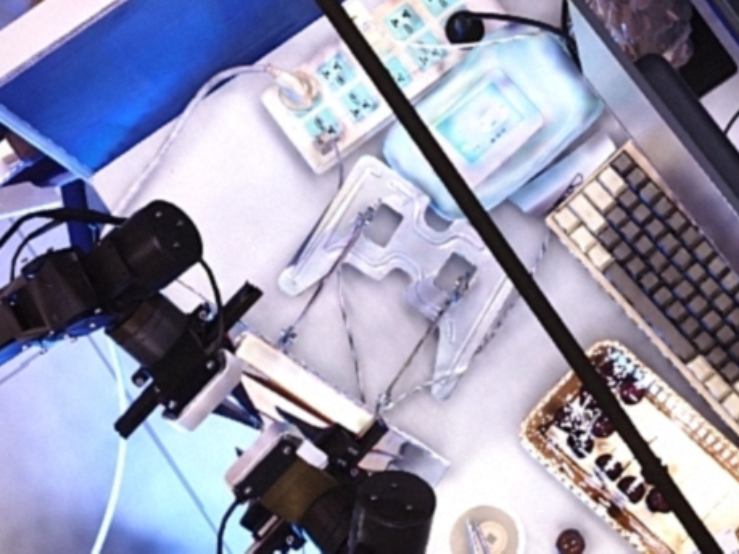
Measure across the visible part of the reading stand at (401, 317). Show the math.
True size ≈ 19.9 cm
Endpoints: (300, 246), (467, 365)
Size in the image = √((467 - 300)² + (365 - 246)²) = 205 px
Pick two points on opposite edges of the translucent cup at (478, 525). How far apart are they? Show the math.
True size ≈ 7.8 cm
Endpoints: (439, 525), (521, 525)
Size in the image = 521 - 439 = 82 px
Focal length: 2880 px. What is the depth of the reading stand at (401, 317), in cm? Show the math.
Depth = focal length · true size / size in the image = 2880 · 19.9 / 205 = 279.6 cm
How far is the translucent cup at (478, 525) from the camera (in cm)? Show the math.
Depth = focal length · true size / size in the image = 2880 · 7.8 / 82 = 274.0 cm
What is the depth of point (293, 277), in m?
2.78
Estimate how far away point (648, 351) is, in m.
2.75
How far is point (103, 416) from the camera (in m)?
3.54
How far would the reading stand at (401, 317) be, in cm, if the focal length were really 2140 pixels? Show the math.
Depth = focal length · true size / size in the image = 2140 · 19.9 / 205 = 207.7 cm
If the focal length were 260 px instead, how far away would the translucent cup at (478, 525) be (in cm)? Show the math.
Depth = focal length · true size / size in the image = 260 · 7.8 / 82 = 24.7 cm
